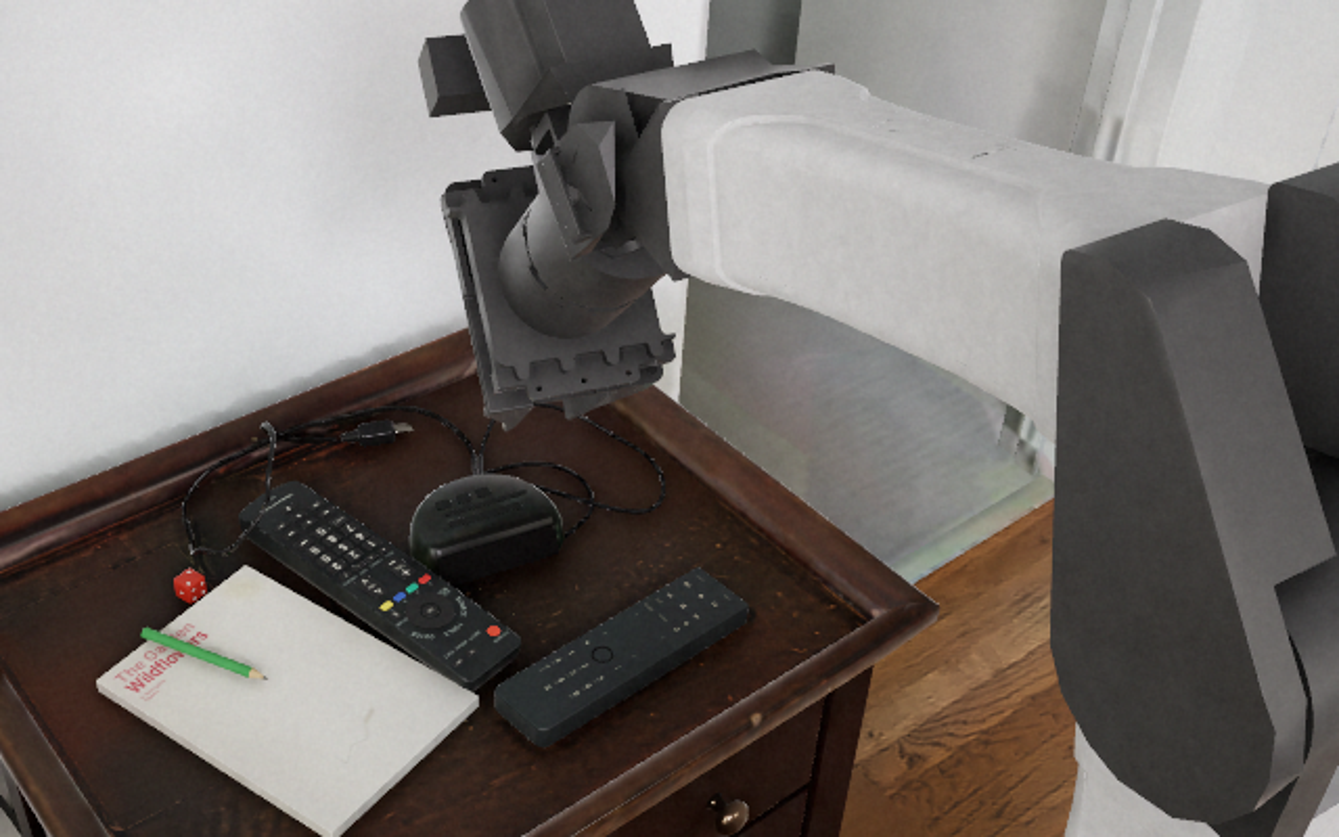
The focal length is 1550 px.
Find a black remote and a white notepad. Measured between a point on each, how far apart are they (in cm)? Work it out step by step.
Black remote: at (413, 603), depth ≈ 95.9 cm
White notepad: at (360, 735), depth ≈ 89.5 cm
Offset in the image plane ≈ 7.1 cm
Depth offset = 95.9 - 89.5 = 6.4 cm
Distance = √(offset in the image plane² + depth offset²) = √(7.1² + 6.4²) = 9.6 cm
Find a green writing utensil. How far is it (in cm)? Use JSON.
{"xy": [201, 653], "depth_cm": 92.9}
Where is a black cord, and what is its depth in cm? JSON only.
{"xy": [293, 440], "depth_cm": 108.4}
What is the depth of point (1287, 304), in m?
0.352
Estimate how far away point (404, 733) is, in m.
0.898
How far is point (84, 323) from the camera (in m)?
1.019
